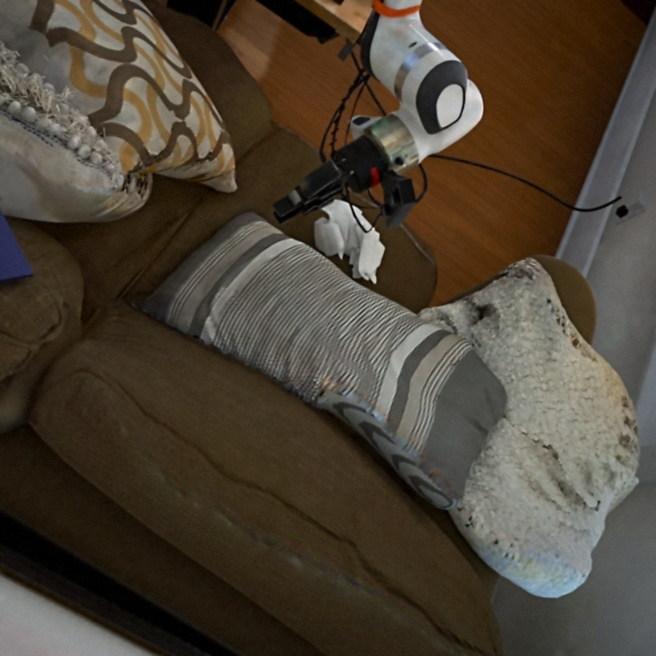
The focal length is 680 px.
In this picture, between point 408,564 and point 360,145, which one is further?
point 360,145

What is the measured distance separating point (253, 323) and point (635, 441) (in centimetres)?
71.6

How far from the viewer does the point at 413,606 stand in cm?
81.0

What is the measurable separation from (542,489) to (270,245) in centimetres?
62.7

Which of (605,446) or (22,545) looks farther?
(22,545)

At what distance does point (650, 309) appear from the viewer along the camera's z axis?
176.4 centimetres

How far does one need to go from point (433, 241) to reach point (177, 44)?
3.523ft

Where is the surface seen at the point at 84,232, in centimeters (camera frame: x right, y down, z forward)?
(-43.2, -16.9, 121.4)

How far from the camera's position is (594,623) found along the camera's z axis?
4.267 feet

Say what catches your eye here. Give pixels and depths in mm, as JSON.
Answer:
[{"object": "couch", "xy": [305, 488], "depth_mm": 846}, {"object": "grey striped pillow", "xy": [231, 278], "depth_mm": 1190}]

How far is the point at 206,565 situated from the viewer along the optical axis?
0.76m

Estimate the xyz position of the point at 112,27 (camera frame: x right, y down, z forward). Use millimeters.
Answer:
(-318, -444, 1009)

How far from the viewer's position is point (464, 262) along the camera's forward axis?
2180 mm

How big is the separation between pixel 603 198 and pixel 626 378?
0.92 meters

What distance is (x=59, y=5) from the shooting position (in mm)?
947

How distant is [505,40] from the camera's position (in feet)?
8.44

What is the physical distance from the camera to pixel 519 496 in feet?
3.56
